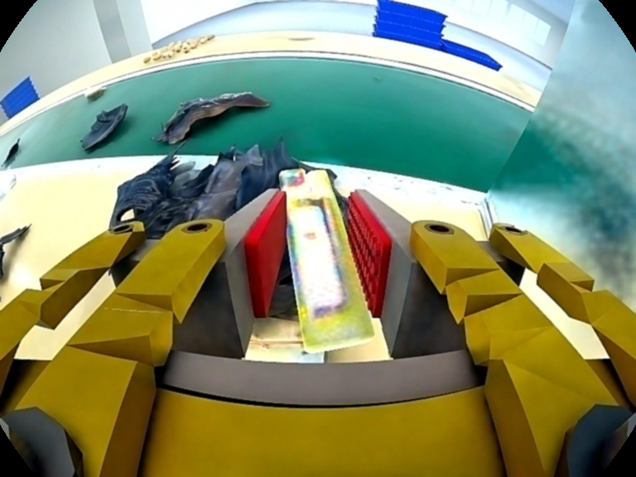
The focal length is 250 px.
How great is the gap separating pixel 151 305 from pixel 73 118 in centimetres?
87.3

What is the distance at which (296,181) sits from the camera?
123 mm

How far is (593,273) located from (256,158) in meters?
0.26

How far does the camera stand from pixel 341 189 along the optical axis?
25.0cm

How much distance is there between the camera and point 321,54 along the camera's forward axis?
0.50m

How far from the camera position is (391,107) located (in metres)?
0.36

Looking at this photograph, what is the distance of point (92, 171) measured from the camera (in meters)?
0.28

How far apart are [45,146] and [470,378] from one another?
0.86 metres

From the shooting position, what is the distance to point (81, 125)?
1.264 ft

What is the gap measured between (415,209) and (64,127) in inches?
34.31

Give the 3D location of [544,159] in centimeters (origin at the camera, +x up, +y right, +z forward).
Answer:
(6.3, 18.0, 13.8)

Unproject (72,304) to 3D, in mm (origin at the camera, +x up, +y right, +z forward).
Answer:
(-9, -35, 23)

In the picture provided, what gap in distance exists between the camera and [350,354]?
16.6cm

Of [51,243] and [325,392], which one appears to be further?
[51,243]

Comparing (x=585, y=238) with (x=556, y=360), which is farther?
(x=585, y=238)

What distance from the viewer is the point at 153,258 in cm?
3.1

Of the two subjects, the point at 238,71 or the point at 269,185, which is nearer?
the point at 269,185
